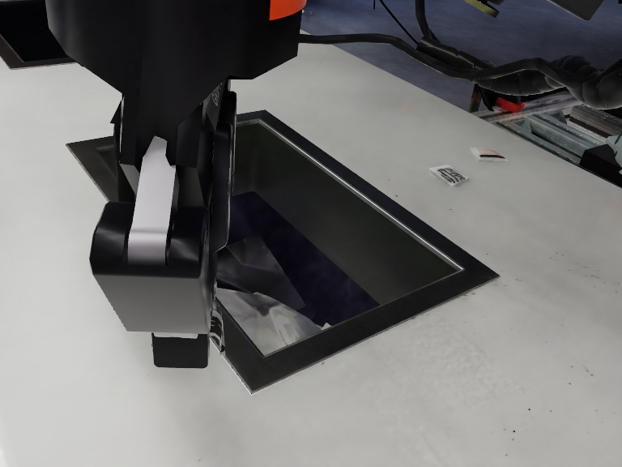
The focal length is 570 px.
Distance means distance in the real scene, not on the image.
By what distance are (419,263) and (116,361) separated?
0.215 meters

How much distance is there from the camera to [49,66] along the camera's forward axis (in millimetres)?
592

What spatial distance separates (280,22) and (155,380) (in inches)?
7.40

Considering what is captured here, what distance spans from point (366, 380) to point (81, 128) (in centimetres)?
33.8

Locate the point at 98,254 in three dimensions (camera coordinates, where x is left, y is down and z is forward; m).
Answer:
(0.051, 0.005, 0.138)

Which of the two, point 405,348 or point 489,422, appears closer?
point 489,422

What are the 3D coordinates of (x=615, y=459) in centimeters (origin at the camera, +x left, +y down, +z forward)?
(-14.2, 10.5, 26.6)

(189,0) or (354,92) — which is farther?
(354,92)

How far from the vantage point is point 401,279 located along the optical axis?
0.425m

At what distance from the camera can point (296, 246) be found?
72.1cm

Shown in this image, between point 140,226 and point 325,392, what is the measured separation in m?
0.166

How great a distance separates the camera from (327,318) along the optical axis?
69.2 cm

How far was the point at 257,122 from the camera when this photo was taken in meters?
0.534

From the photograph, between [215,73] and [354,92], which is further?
[354,92]

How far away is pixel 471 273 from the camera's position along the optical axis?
370mm

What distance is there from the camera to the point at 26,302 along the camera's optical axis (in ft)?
1.013

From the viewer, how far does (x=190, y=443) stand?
0.818 feet
